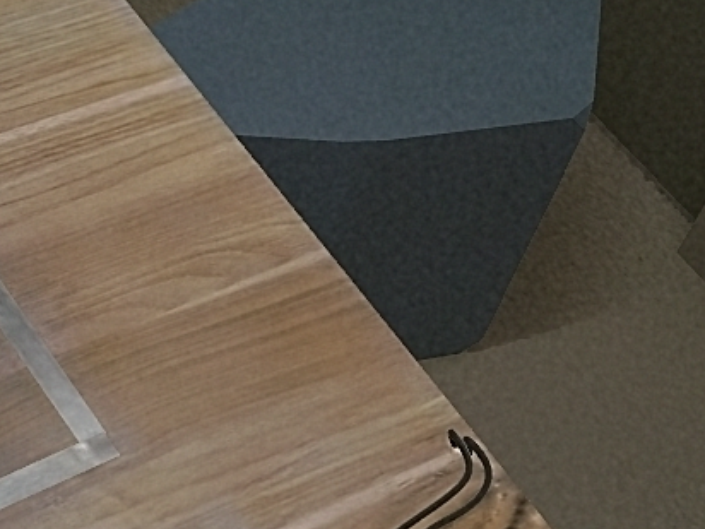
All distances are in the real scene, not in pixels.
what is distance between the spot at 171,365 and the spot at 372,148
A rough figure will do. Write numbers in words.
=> Eighty-five centimetres
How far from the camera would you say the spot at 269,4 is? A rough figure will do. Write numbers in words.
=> Two hundred three centimetres
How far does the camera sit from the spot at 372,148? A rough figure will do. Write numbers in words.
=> One hundred ninety-four centimetres
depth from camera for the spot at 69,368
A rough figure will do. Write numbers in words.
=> One hundred nine centimetres
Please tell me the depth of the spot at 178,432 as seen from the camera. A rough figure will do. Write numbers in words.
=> One hundred eight centimetres
